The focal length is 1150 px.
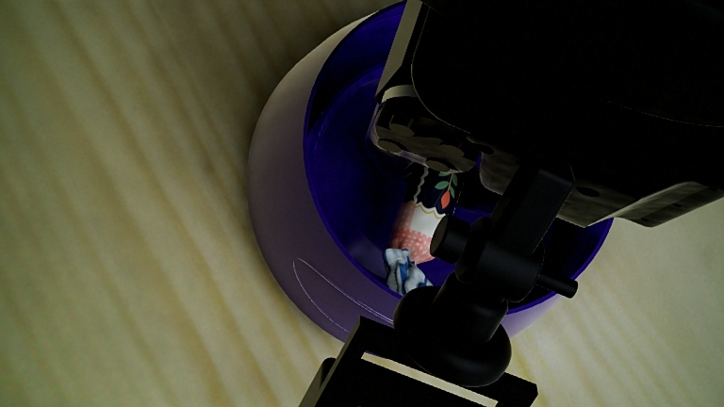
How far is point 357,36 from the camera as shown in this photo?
1.039 feet

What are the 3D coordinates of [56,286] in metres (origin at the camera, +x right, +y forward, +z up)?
(-0.076, 0.286, -0.021)

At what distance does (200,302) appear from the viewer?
0.294m

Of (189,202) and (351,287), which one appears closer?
(351,287)

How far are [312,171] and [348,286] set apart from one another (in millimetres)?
46

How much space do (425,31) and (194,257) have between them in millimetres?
120

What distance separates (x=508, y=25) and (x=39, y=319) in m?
0.153

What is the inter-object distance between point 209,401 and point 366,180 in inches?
2.79

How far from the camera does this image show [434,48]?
0.644ft

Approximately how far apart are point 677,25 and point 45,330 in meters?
0.181

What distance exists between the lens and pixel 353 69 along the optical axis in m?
0.314

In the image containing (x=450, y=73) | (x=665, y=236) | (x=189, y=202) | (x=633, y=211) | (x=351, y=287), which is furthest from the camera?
(x=665, y=236)

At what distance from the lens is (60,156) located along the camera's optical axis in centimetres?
29.3

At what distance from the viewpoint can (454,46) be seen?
197mm

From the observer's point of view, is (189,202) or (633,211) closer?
(633,211)

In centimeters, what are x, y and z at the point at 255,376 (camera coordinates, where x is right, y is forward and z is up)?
(-2.7, 29.3, -4.4)

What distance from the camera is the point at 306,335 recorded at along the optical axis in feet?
0.979

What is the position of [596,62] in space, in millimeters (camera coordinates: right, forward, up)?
(37, 180, 22)

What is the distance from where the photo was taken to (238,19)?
1.023 ft

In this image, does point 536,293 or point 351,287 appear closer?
point 351,287

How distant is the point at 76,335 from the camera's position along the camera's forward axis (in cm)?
28.5

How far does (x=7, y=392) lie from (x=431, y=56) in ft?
0.479

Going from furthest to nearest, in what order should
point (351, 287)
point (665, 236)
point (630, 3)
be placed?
point (665, 236)
point (351, 287)
point (630, 3)
